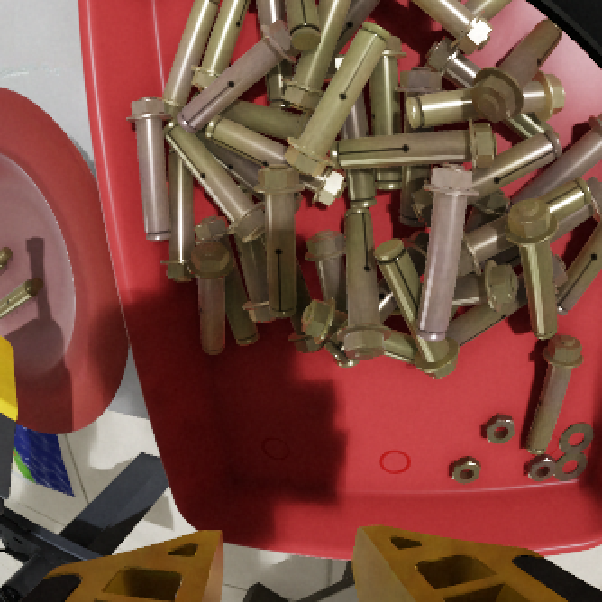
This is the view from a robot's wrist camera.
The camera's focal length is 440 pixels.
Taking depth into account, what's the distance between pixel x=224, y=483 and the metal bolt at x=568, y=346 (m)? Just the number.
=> 0.191
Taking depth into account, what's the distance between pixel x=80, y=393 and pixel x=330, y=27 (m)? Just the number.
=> 0.222
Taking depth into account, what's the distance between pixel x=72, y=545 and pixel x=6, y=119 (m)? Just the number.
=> 0.395
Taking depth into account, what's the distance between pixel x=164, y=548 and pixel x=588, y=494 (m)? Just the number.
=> 0.215
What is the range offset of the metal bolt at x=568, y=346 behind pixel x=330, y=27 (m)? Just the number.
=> 0.025
